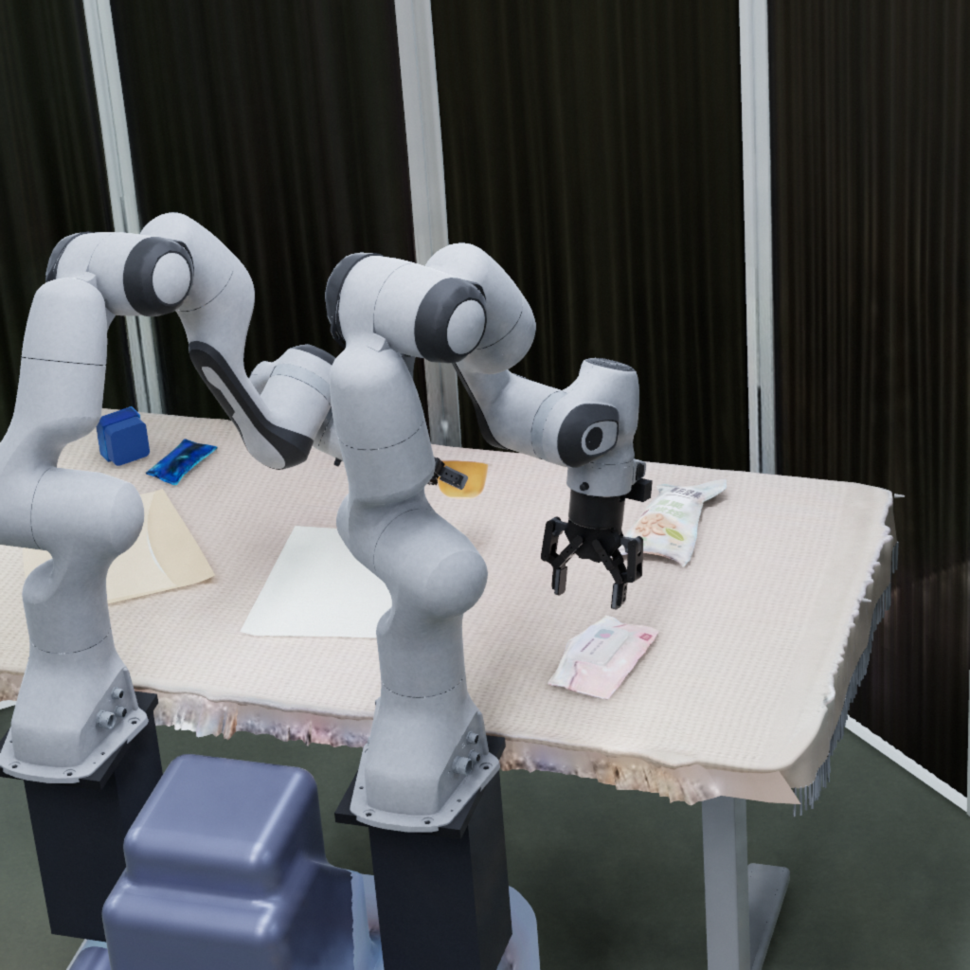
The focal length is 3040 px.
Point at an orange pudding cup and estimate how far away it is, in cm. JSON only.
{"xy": [477, 481], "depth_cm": 438.5}
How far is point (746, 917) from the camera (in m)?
4.629
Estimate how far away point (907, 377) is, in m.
4.773
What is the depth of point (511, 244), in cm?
508.0
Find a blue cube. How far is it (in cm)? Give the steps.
Pixel: (123, 442)
Edges: (114, 412), (130, 462)
Apparent size = sqrt((130 - 114)^2 + (462 - 412)^2) = 52 px
True size: about 8.2 cm
Depth = focal length * true size / apparent size = 3040 * 8.2 / 52 = 479.4 cm
